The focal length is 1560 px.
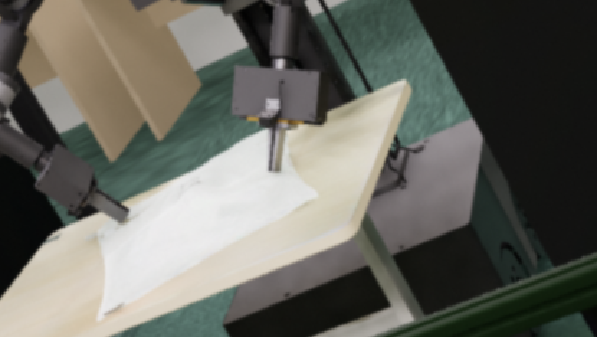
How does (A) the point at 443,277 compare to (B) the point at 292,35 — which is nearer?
(B) the point at 292,35

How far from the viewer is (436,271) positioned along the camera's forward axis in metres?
2.92

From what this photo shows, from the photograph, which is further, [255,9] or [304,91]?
[255,9]

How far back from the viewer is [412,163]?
10.925 feet

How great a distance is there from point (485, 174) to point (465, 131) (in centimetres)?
22.6

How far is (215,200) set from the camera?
2.56 metres

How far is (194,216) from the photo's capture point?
99.92 inches

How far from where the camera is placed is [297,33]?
2.58 metres

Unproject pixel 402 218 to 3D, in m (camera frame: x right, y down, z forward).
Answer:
(0.204, 0.098, 3.069)

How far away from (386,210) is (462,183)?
0.18 meters

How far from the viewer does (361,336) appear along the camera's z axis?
2.65 meters

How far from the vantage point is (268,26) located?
10.585ft

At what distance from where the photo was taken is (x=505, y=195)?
3222mm

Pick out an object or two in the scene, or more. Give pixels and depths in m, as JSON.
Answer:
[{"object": "white cloth", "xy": [228, 189], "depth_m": 2.606}]

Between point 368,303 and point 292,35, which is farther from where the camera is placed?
point 368,303

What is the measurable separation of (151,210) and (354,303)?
1.499 feet

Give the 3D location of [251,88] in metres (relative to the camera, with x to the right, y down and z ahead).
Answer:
(-0.079, -0.133, 2.591)

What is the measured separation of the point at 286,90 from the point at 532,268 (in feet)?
2.83
